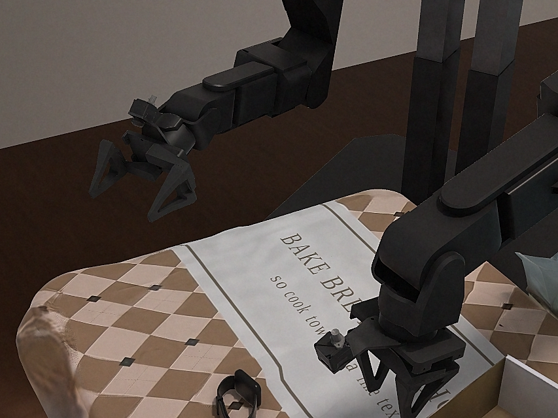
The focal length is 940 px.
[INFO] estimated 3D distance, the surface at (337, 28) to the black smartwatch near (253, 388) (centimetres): 71.6
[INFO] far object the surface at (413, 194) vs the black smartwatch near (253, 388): surface at (413, 194)
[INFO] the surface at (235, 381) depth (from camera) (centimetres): 106.6
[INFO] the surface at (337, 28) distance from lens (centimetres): 154.2
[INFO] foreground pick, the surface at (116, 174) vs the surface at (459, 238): surface at (459, 238)
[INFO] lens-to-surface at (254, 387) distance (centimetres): 104.1
